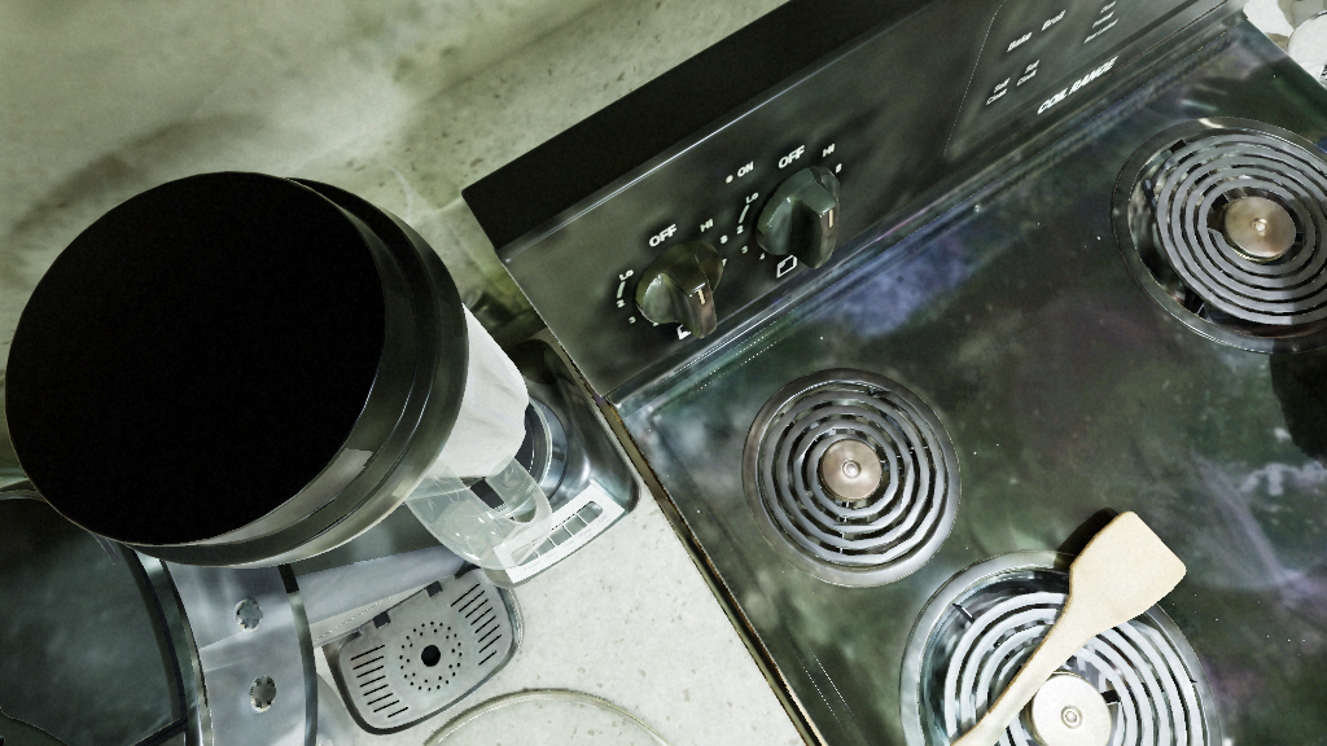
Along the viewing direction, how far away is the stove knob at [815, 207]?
25cm.
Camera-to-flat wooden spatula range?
Looks like 43cm.
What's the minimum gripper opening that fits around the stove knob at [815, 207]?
4cm
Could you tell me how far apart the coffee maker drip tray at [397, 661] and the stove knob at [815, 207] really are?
Roughly 50cm in a straight line.
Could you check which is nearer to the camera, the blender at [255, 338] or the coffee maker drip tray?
It looks like the blender is nearer.
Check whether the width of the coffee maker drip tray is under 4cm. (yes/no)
No
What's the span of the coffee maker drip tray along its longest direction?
Around 15cm, longest side.
